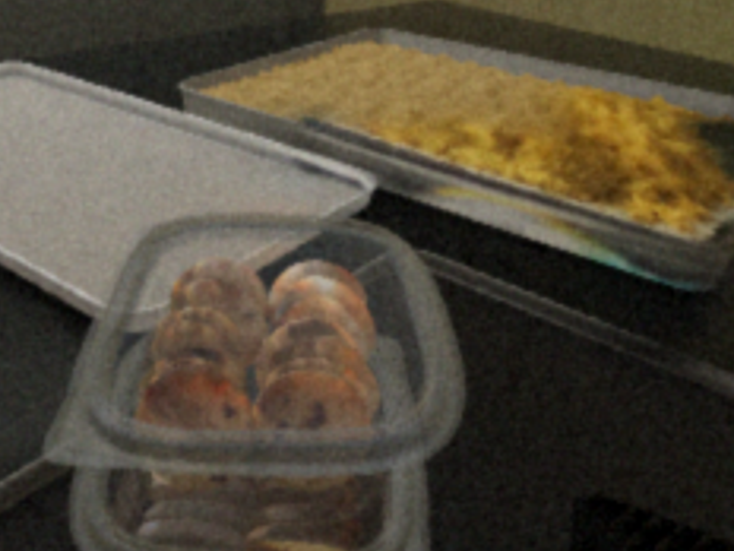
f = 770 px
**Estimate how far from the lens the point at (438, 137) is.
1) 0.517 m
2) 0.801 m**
2) 0.801 m

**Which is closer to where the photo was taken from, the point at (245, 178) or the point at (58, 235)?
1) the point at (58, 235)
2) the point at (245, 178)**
1) the point at (58, 235)

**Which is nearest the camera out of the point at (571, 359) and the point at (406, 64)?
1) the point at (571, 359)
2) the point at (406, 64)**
1) the point at (571, 359)

